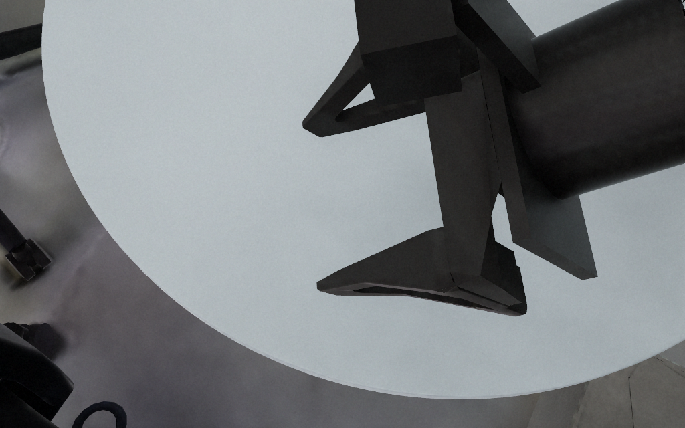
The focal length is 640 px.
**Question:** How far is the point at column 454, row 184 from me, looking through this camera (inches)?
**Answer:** Around 8.2 inches

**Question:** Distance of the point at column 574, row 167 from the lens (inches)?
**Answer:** Around 8.1 inches

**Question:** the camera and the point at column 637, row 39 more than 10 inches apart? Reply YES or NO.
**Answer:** NO

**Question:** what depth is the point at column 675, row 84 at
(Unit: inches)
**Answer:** Around 7.2 inches

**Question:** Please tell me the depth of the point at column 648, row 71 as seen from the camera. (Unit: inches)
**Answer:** Around 7.3 inches

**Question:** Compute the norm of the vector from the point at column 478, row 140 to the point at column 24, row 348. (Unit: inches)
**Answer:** Around 18.0 inches

